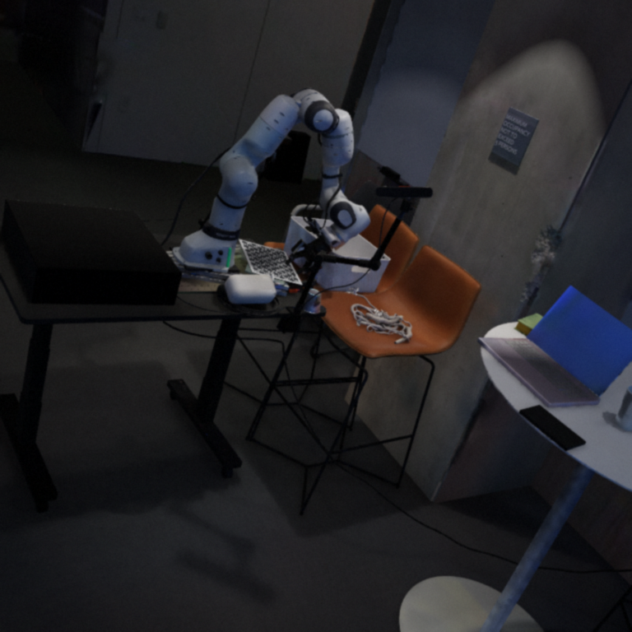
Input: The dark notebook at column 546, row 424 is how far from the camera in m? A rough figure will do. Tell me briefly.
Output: Estimated at 1.8 m.
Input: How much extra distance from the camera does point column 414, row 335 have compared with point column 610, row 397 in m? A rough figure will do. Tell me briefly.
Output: 0.8 m.
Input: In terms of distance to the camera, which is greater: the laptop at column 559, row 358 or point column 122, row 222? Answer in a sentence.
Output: Point column 122, row 222, it's more distant.
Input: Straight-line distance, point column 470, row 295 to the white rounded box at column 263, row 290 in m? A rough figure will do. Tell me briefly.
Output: Approximately 0.8 m.
